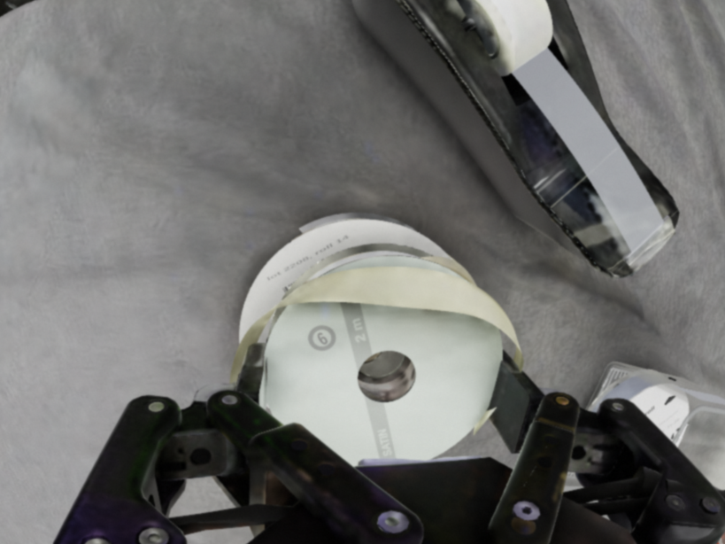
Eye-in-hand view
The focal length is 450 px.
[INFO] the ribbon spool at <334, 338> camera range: 14.2 centimeters
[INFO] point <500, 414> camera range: 14.6 centimeters
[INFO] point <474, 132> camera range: 15.8 centimeters
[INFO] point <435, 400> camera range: 15.3 centimeters
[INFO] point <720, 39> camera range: 18.7 centimeters
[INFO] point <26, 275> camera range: 17.3 centimeters
